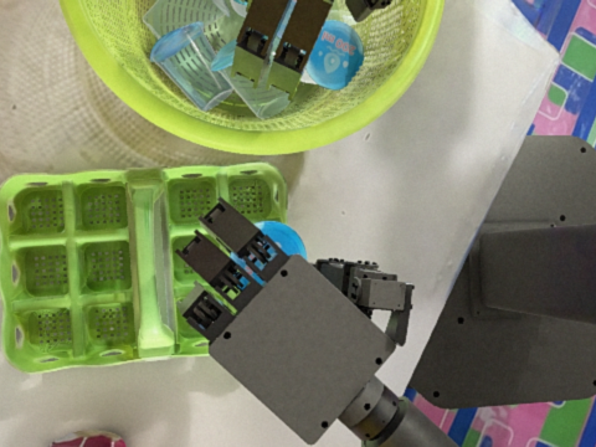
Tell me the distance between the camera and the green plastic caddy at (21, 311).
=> 64.1 cm.
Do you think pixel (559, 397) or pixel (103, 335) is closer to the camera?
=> Pixel (103, 335), by the look of it.
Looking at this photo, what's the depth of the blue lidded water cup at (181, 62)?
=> I'd estimate 65.9 cm.
